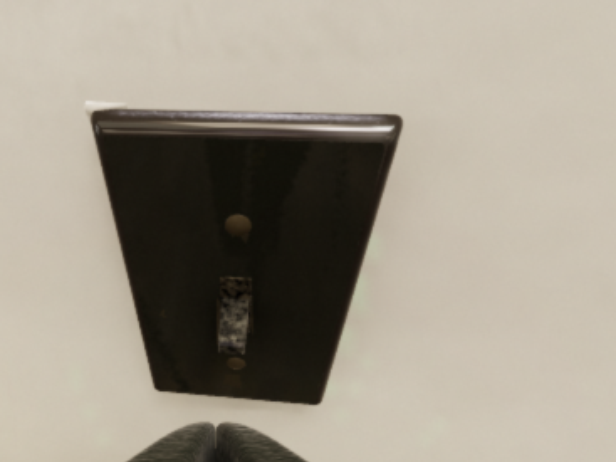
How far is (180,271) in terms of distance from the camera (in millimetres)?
118

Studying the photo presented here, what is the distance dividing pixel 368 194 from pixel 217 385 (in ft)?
0.31

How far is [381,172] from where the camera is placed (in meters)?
0.10

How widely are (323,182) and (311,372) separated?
76mm

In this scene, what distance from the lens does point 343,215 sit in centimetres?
11.0

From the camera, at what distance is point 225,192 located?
0.10 m

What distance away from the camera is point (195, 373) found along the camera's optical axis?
14.9 cm

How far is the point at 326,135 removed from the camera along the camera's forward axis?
3.86 inches

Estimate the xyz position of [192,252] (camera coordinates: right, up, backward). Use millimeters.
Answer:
(-33, -6, -114)

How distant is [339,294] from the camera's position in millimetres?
127

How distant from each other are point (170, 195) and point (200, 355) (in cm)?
6.6

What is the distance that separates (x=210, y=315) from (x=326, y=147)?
0.06 metres

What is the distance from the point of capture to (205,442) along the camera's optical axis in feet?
0.28

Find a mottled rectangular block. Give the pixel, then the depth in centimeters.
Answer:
(227, 336), 11.6 centimeters

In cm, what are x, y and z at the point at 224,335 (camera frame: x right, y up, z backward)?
(-2.5, -3.0, -11.6)
